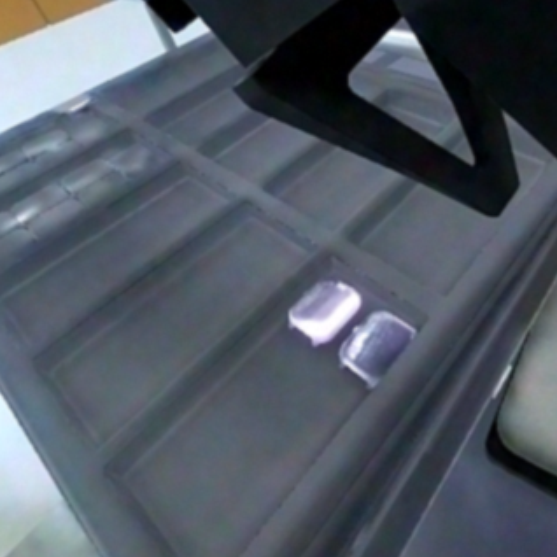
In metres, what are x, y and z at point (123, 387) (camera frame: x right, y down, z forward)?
(-0.094, 0.069, 0.314)

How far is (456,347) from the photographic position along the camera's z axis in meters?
0.249

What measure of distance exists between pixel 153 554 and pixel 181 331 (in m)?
0.134

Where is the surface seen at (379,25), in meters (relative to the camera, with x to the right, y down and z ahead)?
(0.023, -0.059, 0.088)

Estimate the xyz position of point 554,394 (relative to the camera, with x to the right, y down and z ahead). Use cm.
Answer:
(39.5, 16.8, 54.1)

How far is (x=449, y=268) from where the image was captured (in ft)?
0.960

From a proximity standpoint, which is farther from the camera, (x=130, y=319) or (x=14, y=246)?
(x=14, y=246)

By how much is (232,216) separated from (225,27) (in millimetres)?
293

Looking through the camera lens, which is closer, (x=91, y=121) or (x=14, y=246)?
(x=14, y=246)

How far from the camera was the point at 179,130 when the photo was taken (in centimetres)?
49.6

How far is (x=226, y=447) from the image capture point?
0.270 meters

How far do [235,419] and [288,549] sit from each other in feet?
0.269

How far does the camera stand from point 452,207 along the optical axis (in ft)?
1.058

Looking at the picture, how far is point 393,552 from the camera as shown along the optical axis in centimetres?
26.3

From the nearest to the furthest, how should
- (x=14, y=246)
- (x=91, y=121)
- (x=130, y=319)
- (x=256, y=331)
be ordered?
1. (x=256, y=331)
2. (x=130, y=319)
3. (x=14, y=246)
4. (x=91, y=121)

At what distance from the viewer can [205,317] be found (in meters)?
0.329

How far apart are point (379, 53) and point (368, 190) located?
0.681 metres

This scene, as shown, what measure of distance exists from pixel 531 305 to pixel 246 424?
240 mm

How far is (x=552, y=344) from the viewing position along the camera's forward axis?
1.906 feet

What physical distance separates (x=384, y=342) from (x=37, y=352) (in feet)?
0.748

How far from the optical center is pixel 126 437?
0.891ft

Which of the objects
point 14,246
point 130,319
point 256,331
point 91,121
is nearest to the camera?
point 256,331
